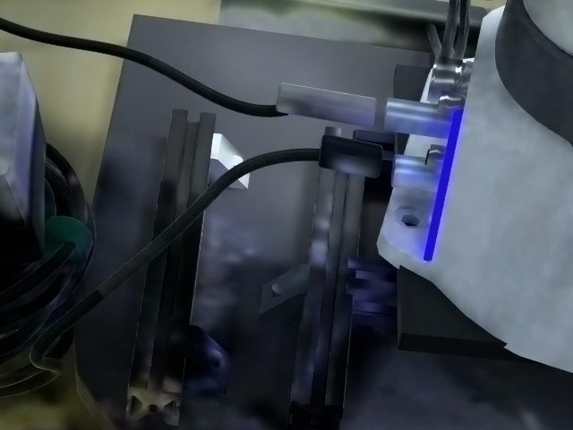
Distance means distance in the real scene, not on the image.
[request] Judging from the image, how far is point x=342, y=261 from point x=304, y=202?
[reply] 2.6 inches
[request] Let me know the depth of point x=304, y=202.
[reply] 34.7 inches
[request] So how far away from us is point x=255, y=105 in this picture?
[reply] 31.6 inches
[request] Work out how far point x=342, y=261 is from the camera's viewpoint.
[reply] 32.4 inches
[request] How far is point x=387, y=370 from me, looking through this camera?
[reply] 31.5 inches
